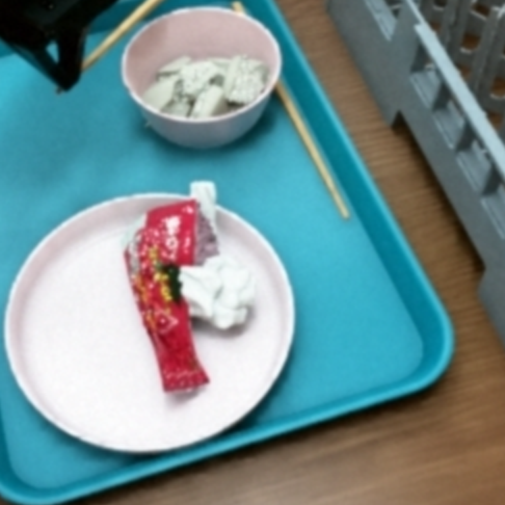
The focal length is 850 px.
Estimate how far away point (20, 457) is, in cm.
52.2
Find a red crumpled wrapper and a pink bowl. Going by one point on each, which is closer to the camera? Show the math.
Red crumpled wrapper: pixel (160, 253), depth ≈ 54.8 cm
Pink bowl: pixel (216, 37), depth ≈ 68.1 cm
Depths: 54.8 < 68.1
Closer: red crumpled wrapper
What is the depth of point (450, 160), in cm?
56.8
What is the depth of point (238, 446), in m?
0.496
